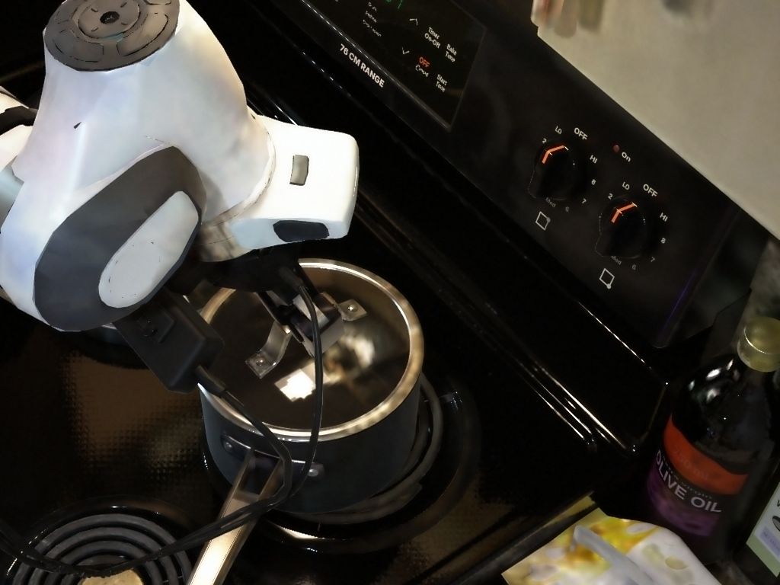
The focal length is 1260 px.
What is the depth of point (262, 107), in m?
1.32
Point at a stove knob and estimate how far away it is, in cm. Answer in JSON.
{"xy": [557, 164], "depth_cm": 94.5}
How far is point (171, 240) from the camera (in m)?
0.67
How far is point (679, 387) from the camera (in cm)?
102.2
